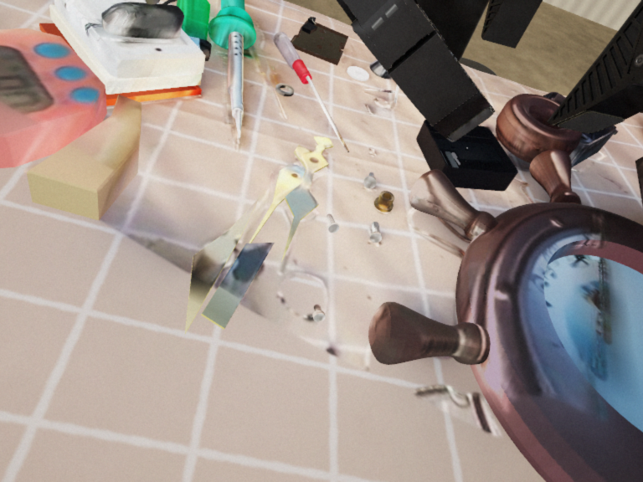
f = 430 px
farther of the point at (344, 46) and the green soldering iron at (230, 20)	point at (344, 46)
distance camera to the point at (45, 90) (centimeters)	20.9
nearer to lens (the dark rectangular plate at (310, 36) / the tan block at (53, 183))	tan block
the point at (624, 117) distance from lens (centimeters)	21.5
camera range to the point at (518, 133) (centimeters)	29.8
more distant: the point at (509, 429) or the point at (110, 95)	point at (110, 95)
